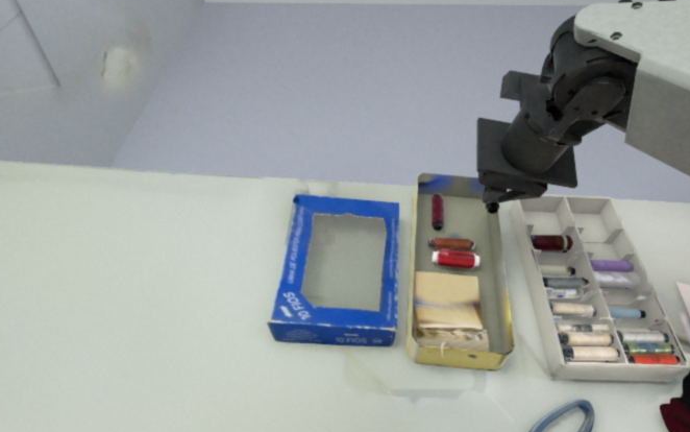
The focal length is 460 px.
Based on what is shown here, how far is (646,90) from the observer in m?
0.30

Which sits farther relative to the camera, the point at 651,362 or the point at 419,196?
the point at 419,196

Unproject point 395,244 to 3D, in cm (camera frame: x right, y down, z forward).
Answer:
(6.4, 3.6, 56.6)

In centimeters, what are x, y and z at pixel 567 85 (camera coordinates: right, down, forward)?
(16.9, -9.9, 34.1)

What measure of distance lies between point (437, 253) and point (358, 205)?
0.12 metres

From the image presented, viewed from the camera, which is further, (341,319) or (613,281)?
(613,281)

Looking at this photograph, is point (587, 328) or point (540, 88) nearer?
point (540, 88)

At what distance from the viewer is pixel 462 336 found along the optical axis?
19.78 inches

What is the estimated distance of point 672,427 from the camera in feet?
1.49

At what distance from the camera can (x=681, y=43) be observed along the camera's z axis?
284 millimetres

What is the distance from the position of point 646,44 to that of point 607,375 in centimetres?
35.5

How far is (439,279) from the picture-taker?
53.8 cm

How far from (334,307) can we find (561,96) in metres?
0.31

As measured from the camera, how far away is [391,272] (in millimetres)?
538

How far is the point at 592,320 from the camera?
54.0cm

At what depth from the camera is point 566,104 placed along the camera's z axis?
0.36 meters

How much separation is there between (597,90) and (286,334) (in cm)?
38.1
